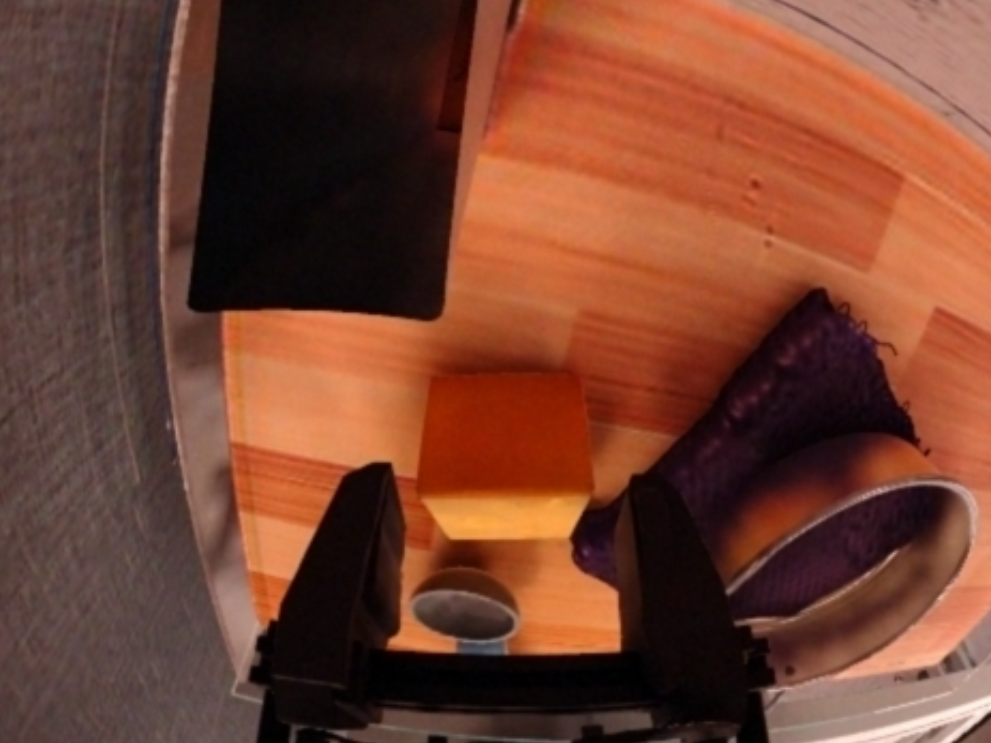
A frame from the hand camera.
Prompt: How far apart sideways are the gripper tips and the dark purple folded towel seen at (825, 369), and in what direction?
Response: Roughly 8.1 centimeters to the right for the dark purple folded towel seen at (825, 369).

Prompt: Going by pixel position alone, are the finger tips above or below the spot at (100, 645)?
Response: The finger tips appear above the spot at (100, 645) in the photo.

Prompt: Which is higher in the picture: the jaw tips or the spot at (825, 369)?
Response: The spot at (825, 369) is higher in the picture.

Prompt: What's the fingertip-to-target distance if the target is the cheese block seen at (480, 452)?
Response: Distance is 1.5 centimeters.

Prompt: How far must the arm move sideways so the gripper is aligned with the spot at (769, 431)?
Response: Estimate: 6.8 centimeters to the right.

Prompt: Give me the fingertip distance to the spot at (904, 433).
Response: Close to 12.0 centimeters.

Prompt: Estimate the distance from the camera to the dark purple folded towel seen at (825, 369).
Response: Roughly 12.1 centimeters.

